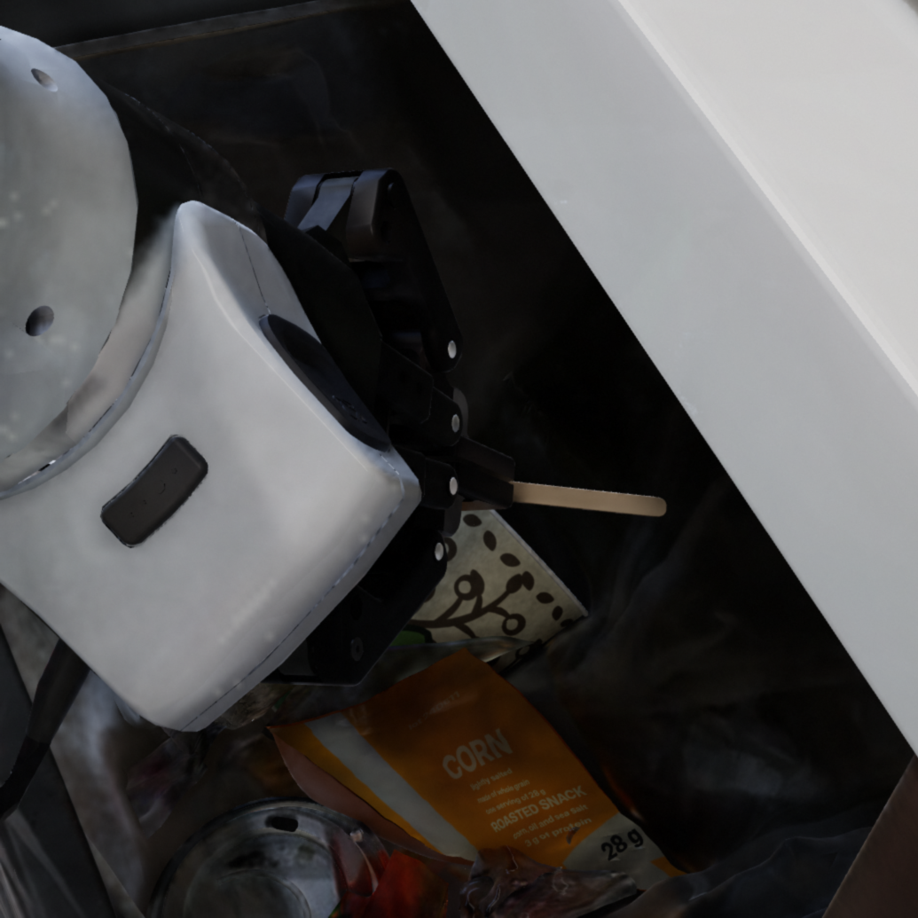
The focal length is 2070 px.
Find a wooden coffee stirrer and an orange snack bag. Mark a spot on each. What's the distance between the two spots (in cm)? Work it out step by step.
Wooden coffee stirrer: pixel (615, 500), depth ≈ 59.3 cm
Orange snack bag: pixel (435, 790), depth ≈ 73.3 cm
Offset in the image plane ≈ 12.8 cm
Depth offset = 73.3 - 59.3 = 14.0 cm
Total distance = sqrt(offset in the image plane^2 + depth offset^2) = sqrt(12.8^2 + 14.0^2) = 19.0 cm
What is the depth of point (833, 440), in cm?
22.7
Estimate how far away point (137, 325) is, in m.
0.361
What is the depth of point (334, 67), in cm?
70.3
